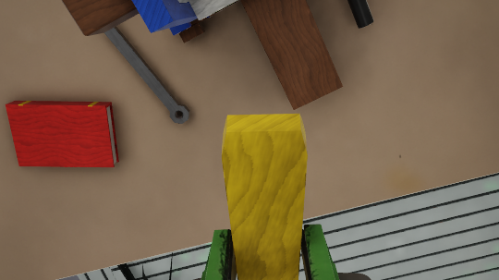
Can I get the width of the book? about 0.073 m
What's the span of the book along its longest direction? about 0.106 m
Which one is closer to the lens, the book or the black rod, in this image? the black rod
